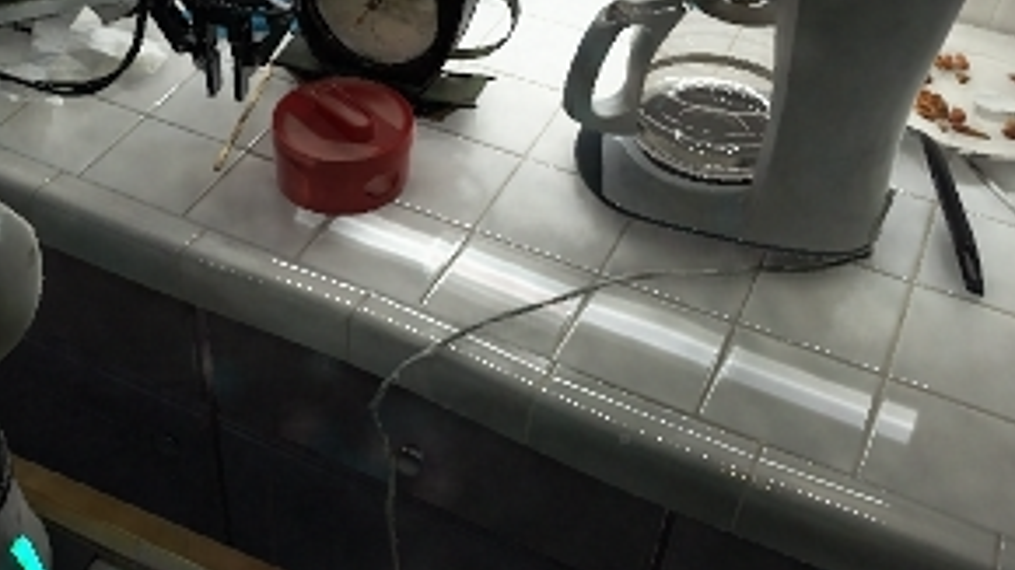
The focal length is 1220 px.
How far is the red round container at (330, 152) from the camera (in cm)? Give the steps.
Real size ≈ 11.6 cm
Opposite edges: (273, 146), (412, 146)
Size in pixels = 412 − 273 = 139 px
Depth = focal length × real size ÷ size in pixels = 1220 × 11.6 ÷ 139 = 101.8 cm
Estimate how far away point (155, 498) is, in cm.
129.2
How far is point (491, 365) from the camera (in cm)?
90.5
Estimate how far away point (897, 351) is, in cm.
91.9
